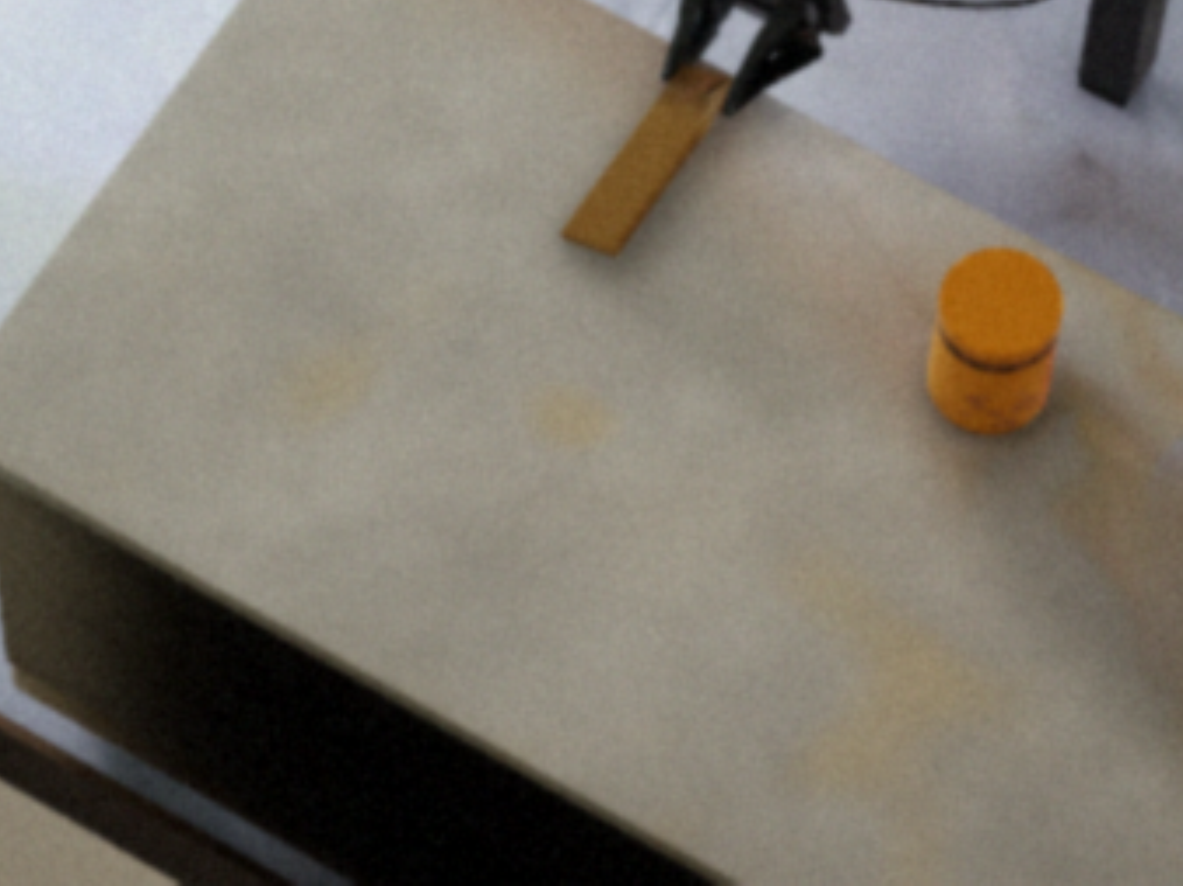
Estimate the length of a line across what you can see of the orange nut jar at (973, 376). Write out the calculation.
Actual size ≈ 7.6 cm
Endpoints: (927, 370), (1049, 387)
Apparent size = √((1049 - 927)² + (387 - 370)²) = 123 px
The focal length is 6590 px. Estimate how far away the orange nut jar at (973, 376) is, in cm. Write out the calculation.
Distance from the camera = focal length × actual size / apparent size = 6590 × 7.6 / 123 = 407.2 cm
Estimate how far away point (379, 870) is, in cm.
434.3
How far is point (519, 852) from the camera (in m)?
4.18
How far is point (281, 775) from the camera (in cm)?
430.5
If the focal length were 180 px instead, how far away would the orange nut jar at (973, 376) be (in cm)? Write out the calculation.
Distance from the camera = focal length × actual size / apparent size = 180 × 7.6 / 123 = 11.1 cm
